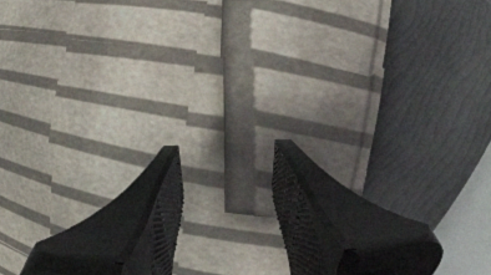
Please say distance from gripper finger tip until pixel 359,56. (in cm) Around 7.6 cm to pixel 359,56.
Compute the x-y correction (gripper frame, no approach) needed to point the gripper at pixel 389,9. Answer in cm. You'd move 7.9 cm to the right and 5.7 cm up.
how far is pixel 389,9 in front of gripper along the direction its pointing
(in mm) Pixel 389,9 is 41 mm ahead.
